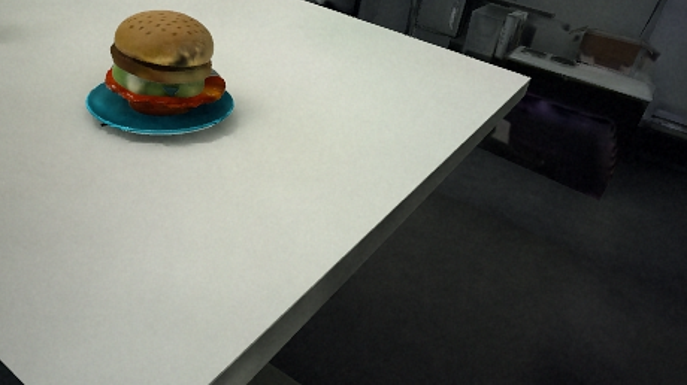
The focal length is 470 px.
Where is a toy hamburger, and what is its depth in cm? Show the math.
Pixel: (142, 70)
Opposite edges: (165, 10), (165, 116)
Apparent size = 116 - 10 = 106 px
Physical size ~ 7.5 cm
Distance from the camera = focal length * physical size / apparent size = 470 * 7.5 / 106 = 33.3 cm
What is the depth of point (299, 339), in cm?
110.6
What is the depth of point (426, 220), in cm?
162.8
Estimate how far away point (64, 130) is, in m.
0.310
